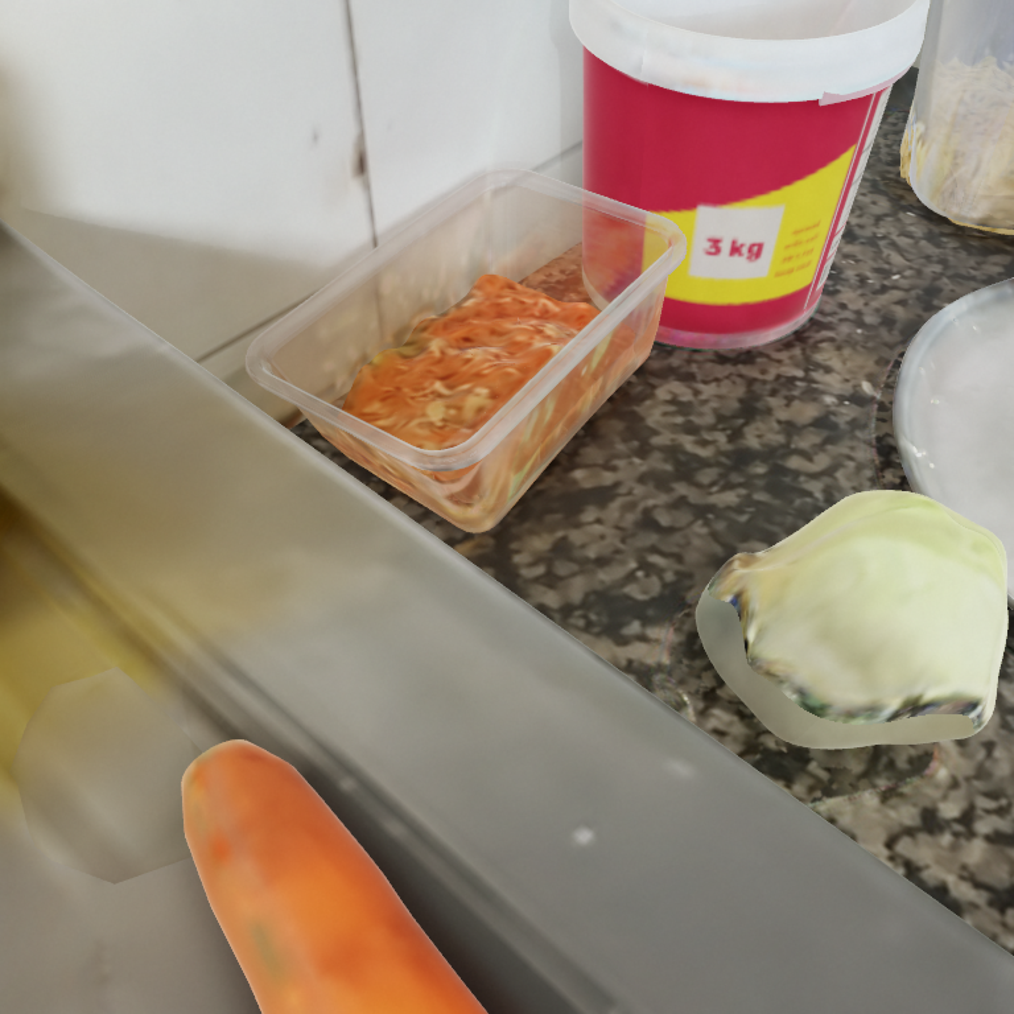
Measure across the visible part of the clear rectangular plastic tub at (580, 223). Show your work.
Real size ≈ 14.1 cm
Edge pixels: (391, 236), (591, 416)
Apparent size = √((591 - 391)² + (416 - 236)²) = 269 px
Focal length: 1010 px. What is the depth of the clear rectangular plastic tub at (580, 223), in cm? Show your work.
Distance from the camera = focal length · real size / apparent size = 1010 · 14.1 / 269 = 52.9 cm
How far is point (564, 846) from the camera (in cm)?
21.1
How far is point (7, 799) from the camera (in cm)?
22.6
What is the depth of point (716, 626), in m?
0.431
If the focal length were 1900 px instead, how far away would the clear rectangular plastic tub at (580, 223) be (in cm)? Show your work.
Distance from the camera = focal length · real size / apparent size = 1900 · 14.1 / 269 = 99.6 cm
